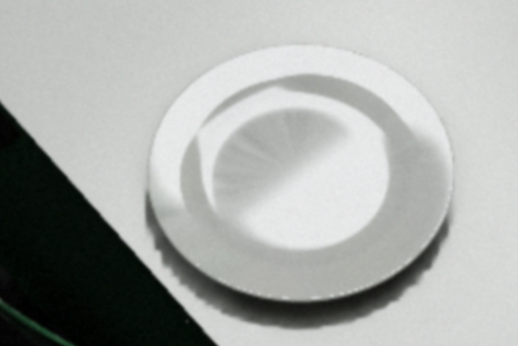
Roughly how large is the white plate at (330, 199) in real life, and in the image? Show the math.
True size ≈ 26.1 cm
Edge pixels: (147, 173), (454, 173)
Apparent size = 454 - 147 = 307 px
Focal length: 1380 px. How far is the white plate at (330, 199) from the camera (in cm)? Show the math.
Distance from the camera = focal length * true size / apparent size = 1380 * 26.1 / 307 = 117.3 cm
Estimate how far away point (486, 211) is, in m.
1.173
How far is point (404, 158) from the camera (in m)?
1.191
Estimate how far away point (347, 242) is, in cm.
115.9
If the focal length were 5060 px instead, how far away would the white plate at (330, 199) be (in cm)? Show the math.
Distance from the camera = focal length * true size / apparent size = 5060 * 26.1 / 307 = 430.2 cm
